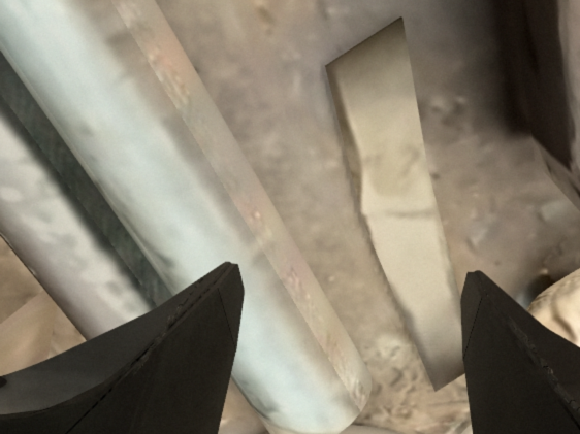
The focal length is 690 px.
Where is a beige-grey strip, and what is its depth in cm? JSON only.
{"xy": [384, 160], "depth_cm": 25.8}
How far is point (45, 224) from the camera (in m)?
0.22
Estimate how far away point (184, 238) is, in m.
0.22
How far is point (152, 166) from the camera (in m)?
0.21
